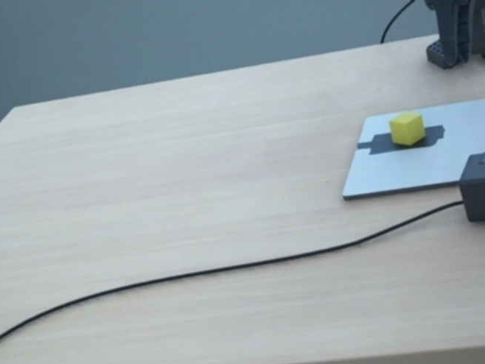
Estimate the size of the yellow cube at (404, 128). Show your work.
Actual span ≈ 3.5 cm
Edges: (390, 132), (423, 125)
Span in the image = sqrt((423 - 390)^2 + (132 - 125)^2) = 34 px
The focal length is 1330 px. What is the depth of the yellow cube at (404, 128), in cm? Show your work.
Depth = focal length * actual span / span in the image = 1330 * 3.5 / 34 = 136.9 cm
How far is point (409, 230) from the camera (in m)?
1.217
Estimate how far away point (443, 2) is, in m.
1.318
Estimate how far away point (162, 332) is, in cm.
116.5
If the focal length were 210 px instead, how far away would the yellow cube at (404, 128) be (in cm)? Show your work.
Depth = focal length * actual span / span in the image = 210 * 3.5 / 34 = 21.6 cm
